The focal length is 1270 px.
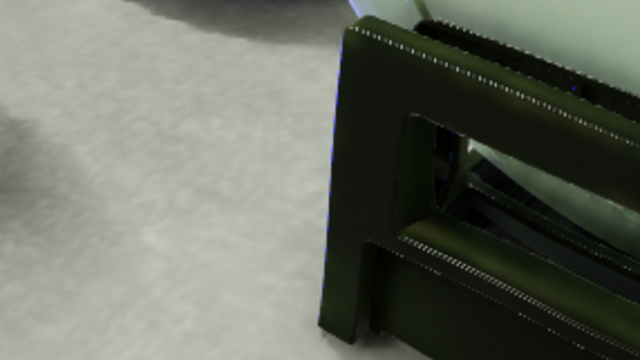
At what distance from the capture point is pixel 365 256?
0.27 meters

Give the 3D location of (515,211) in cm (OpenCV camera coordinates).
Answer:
(4.2, 0.7, 27.7)

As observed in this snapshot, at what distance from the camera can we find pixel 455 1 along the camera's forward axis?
240 mm

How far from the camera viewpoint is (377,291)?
277 mm

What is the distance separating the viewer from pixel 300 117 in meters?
0.35

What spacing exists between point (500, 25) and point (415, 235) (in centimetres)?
4.7

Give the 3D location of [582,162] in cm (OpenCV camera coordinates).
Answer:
(4.6, -0.3, 22.1)

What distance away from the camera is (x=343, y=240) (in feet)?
0.88

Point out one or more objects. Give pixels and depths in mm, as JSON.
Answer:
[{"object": "black plate rack", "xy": [524, 269], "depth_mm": 251}]

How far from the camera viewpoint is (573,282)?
24.9cm

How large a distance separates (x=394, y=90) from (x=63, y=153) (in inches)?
4.89

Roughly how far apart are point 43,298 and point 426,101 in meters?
0.11

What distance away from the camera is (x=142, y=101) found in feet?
1.16

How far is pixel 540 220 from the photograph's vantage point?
27.4 cm
